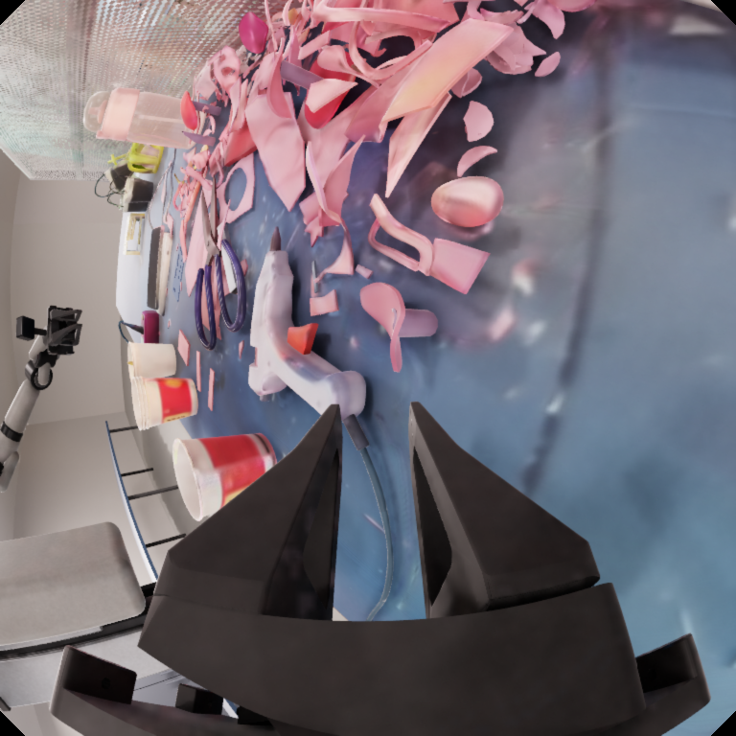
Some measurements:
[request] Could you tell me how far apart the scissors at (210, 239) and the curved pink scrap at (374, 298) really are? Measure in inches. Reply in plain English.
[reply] ~10.4 inches
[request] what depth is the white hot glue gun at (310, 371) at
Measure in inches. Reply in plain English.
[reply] Roughly 8.2 inches.
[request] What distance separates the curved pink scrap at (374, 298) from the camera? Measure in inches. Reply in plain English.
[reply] About 6.9 inches.
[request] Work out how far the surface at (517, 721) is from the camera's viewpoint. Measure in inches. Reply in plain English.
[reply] Its depth is about 0.9 inches.
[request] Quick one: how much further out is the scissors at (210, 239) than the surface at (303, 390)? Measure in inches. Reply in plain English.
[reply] The scissors at (210, 239) is farther by 5.1 inches.
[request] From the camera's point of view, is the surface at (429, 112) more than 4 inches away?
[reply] yes
